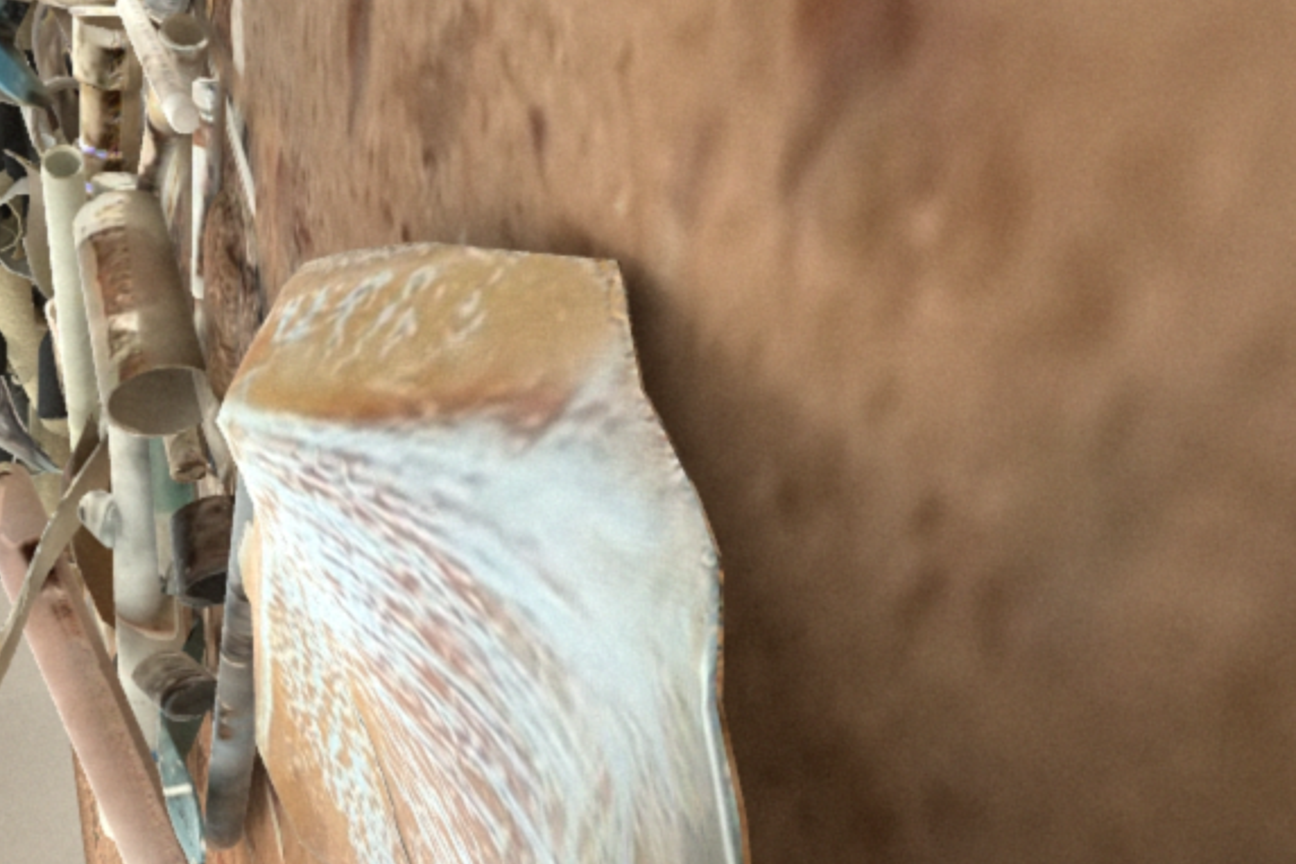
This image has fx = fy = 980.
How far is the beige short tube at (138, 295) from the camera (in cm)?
52.3
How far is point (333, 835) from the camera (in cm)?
30.6
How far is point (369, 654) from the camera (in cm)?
20.4
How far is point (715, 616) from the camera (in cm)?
9.2
